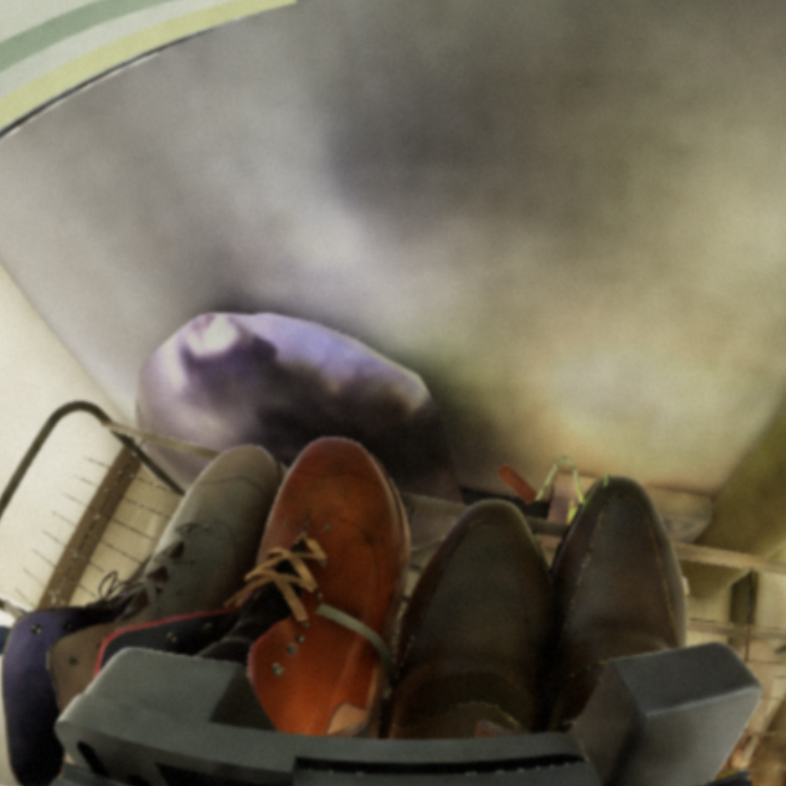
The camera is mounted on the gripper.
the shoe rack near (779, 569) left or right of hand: right
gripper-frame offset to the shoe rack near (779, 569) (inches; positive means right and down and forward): 12.1, 1.7, 6.0
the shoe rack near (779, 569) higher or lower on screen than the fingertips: higher
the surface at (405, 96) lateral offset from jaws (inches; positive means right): -0.5
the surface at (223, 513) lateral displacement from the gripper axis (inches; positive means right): -5.6
